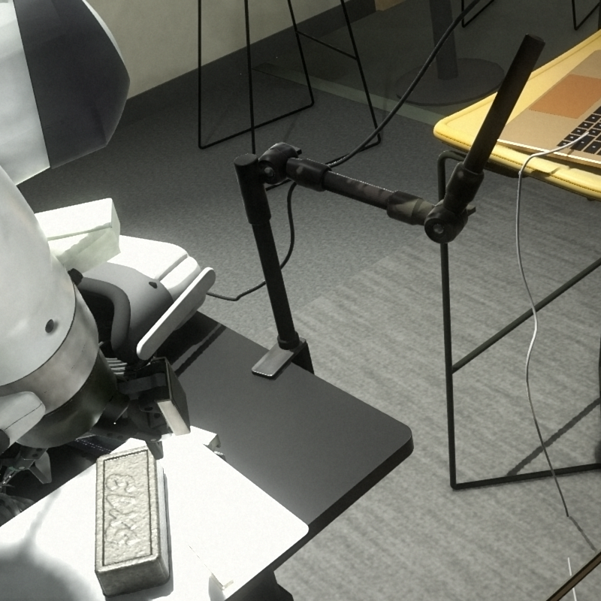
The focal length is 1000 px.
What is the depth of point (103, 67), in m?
0.514
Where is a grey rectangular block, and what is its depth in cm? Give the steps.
Position in the image: (136, 490)
Opposite edges: (94, 523), (167, 519)
Span in the image = √((167 - 94)² + (523 - 519)²) = 73 px
Physical span ≈ 5.7 cm
Distance = focal length × physical span / span in the image = 1000 × 5.7 / 73 = 78.1 cm
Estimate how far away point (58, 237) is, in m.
0.602
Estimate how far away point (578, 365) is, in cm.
210.1
